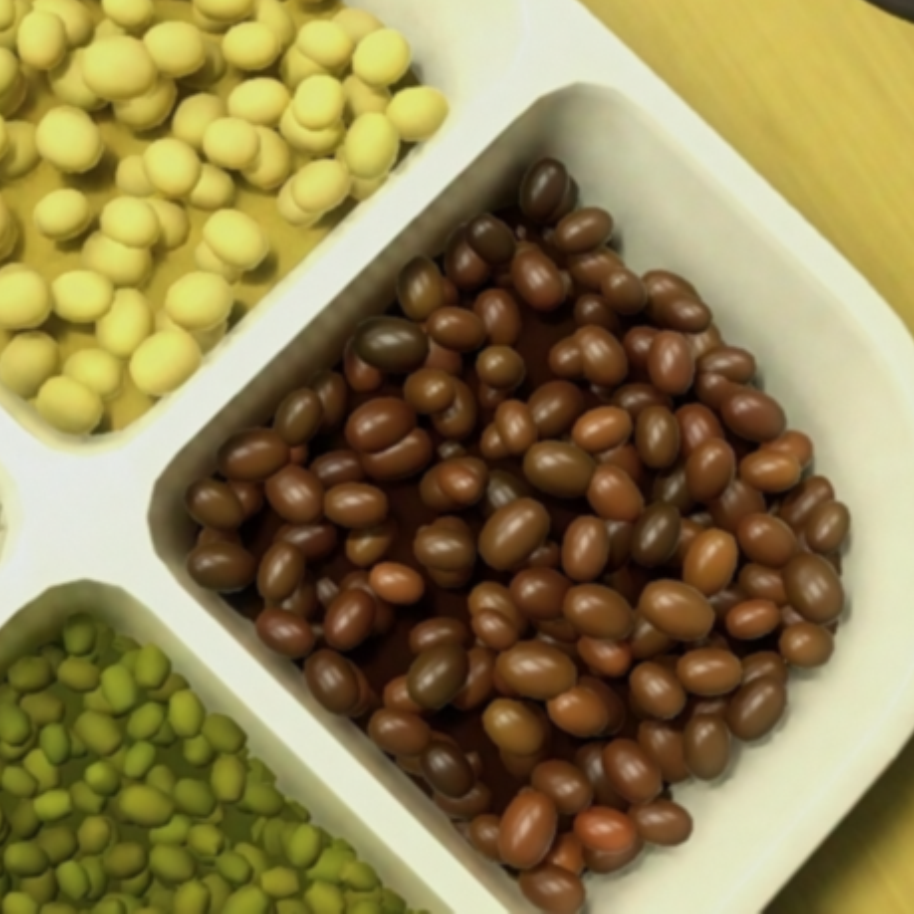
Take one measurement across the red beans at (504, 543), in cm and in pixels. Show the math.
True span ~ 2.5 cm
Endpoints: (414, 540), (629, 548)
Apparent span = sqrt((629 - 414)**2 + (548 - 540)**2) = 215 px
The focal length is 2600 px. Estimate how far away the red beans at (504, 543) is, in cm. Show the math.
Distance from the camera = focal length * true span / apparent span = 2600 * 2.5 / 215 = 30.2 cm
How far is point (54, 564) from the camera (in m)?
0.281
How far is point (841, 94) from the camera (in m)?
0.321
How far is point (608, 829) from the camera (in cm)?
28.9
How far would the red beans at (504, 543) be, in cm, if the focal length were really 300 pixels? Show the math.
Distance from the camera = focal length * true span / apparent span = 300 * 2.5 / 215 = 3.5 cm
